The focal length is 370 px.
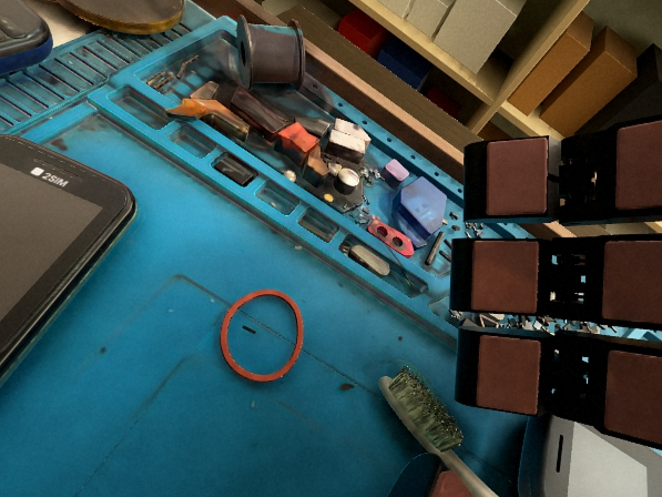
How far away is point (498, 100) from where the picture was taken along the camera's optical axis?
96.2cm

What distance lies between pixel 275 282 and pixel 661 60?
1.218 meters

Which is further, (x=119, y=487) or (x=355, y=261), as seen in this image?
(x=355, y=261)

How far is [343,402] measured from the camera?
4.80 inches

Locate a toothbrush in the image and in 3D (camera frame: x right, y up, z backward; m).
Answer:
(424, 405), at (0.031, -0.051, -0.115)

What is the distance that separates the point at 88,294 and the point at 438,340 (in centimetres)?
12.1

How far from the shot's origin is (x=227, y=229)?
0.467 ft

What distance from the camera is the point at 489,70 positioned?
1.046 meters

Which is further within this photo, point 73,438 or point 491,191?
point 491,191

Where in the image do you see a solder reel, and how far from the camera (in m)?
(255,49), 0.166 m

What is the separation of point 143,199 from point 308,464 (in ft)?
0.342

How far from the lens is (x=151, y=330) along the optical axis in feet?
0.382

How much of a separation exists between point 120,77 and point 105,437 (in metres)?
0.129

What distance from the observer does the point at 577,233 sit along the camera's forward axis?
22.35 inches

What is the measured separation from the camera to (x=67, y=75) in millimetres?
155

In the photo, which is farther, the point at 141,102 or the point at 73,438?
the point at 141,102

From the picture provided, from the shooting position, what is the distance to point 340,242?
0.149 meters

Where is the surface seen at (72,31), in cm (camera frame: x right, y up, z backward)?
(-10.3, 8.7, -17.0)

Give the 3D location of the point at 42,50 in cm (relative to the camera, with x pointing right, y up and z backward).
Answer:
(-9.6, 6.6, -14.1)
